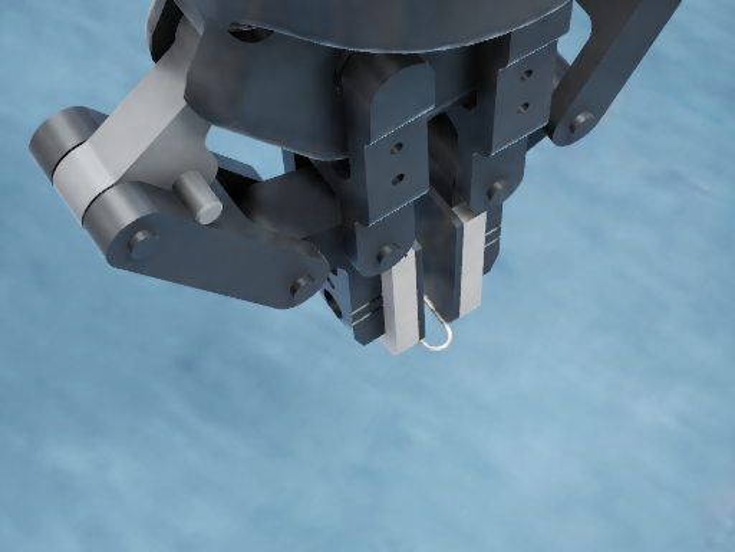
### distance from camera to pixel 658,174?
51.3 cm

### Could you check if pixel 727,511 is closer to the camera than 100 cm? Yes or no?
Yes

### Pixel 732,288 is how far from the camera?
49.6 cm

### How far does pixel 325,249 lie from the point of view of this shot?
37.7 cm

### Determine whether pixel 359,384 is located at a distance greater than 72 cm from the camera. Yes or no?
No

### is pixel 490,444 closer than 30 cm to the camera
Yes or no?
No

